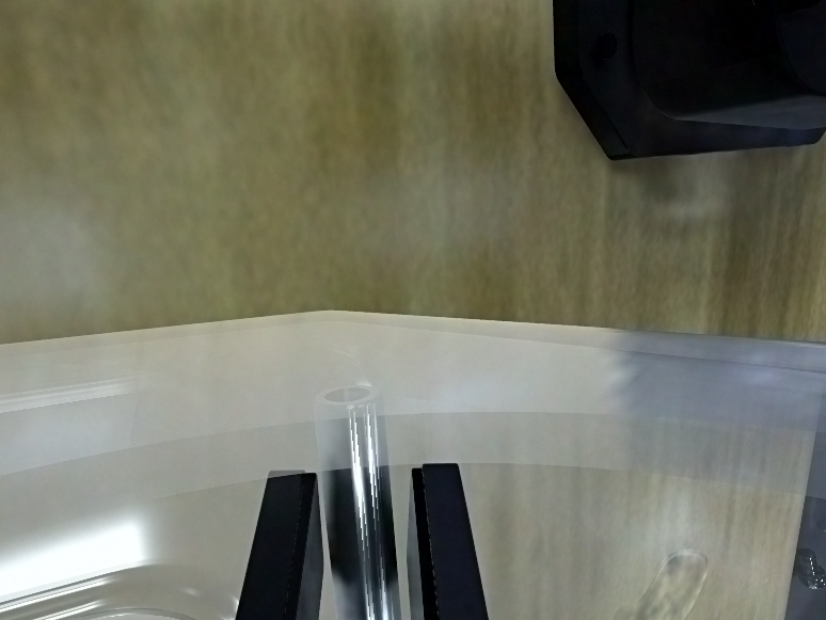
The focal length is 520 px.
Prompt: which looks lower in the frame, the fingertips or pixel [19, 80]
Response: the fingertips

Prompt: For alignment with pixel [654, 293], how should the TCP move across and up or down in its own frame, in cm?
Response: right 6.9cm, up 1.5cm

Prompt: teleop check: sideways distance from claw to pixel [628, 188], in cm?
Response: right 5.7cm

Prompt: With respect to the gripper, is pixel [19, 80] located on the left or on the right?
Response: left

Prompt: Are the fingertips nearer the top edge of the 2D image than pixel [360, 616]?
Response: yes

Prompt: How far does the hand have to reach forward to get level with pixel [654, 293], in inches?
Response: 2.2in

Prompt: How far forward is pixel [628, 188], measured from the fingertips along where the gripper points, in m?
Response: 0.056m

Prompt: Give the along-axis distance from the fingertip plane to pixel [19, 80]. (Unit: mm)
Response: 13mm

